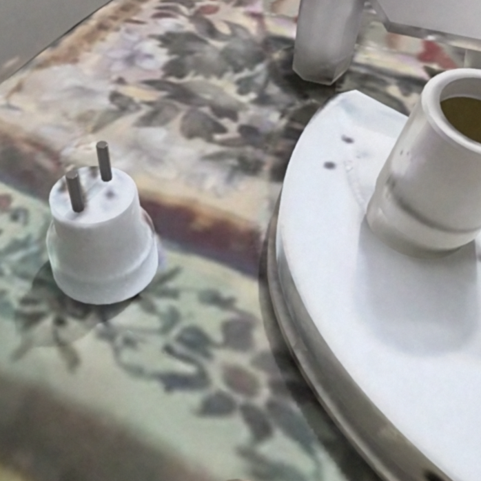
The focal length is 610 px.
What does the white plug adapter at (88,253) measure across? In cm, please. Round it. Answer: About 4 centimetres.
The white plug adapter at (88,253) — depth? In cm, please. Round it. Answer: About 22 centimetres.
